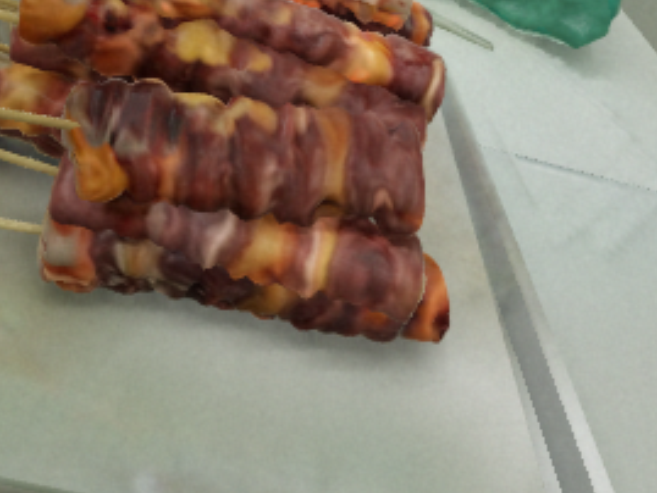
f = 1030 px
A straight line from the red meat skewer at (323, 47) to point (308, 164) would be 6.9 centimetres long.
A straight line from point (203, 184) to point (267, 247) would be 4.1 centimetres long.
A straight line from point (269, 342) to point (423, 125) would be 13.3 centimetres long.
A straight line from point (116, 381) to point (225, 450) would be 5.4 centimetres long.
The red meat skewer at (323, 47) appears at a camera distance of 50.7 centimetres.
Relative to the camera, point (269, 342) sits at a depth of 48.8 centimetres.
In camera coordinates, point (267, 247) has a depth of 46.4 centimetres.
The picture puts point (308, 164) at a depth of 47.7 centimetres.
